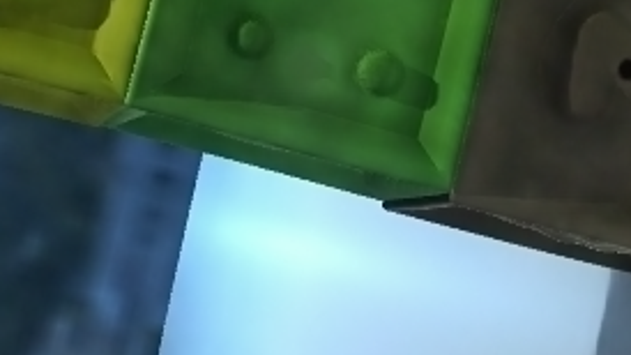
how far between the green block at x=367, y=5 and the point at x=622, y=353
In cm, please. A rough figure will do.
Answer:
10
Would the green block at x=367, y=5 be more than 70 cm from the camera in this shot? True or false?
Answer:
False.
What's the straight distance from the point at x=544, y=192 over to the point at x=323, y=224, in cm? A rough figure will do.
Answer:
41
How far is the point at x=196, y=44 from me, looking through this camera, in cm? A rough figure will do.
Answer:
34
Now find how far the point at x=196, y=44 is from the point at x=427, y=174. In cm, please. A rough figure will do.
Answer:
4
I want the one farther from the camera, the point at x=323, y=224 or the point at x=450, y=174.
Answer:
point at x=323, y=224
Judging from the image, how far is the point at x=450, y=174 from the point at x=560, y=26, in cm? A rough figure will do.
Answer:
3
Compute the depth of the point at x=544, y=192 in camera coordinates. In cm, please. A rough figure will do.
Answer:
35
